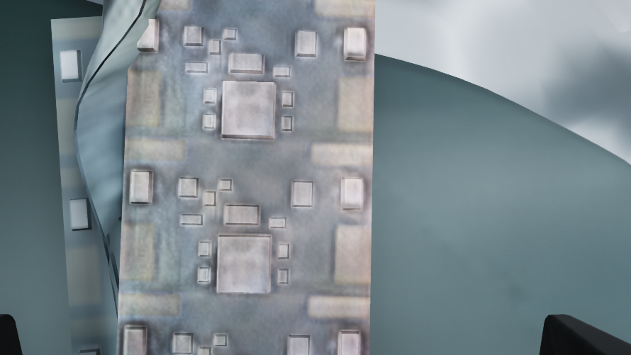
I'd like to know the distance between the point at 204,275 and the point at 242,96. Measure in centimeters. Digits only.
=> 2.6
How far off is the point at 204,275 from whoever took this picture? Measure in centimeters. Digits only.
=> 10.1
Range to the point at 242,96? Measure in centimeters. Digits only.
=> 10.1
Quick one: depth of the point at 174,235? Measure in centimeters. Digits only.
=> 10.2
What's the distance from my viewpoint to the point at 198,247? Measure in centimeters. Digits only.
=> 10.2
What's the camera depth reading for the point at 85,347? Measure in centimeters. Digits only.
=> 10.4
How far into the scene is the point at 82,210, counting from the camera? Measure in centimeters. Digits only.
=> 10.4
